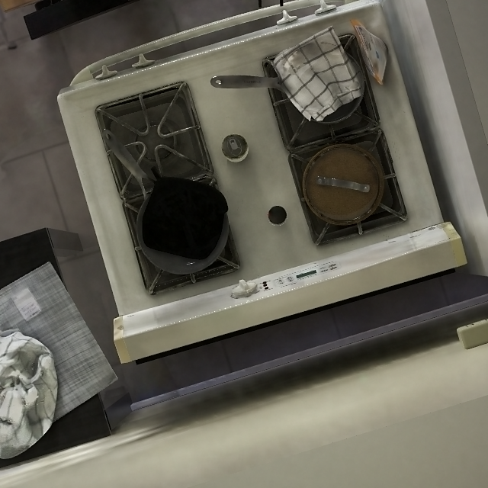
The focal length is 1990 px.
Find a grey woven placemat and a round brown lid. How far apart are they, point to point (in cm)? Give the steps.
Grey woven placemat: pixel (42, 289), depth ≈ 462.4 cm
Round brown lid: pixel (346, 192), depth ≈ 439.0 cm
Gap across the image ≈ 73.0 cm
Depth gap = 462.4 - 439.0 = 23.4 cm
Straight-line distance = sqrt(gap across the image^2 + depth gap^2) = sqrt(73.0^2 + 23.4^2) = 76.7 cm
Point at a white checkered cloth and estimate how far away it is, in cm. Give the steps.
Position in the image: (317, 65)
Edges: (298, 43), (338, 107)
Span in pixels = sqrt((338 - 298)^2 + (107 - 43)^2) = 75 px
Real span ≈ 16.6 cm
Distance from the camera = focal length * real span / span in pixels = 1990 * 16.6 / 75 = 440.5 cm
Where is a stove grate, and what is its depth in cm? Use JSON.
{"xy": [378, 130], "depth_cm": 444.7}
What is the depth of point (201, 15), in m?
5.369
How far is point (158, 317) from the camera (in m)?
4.245
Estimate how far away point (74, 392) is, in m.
4.622
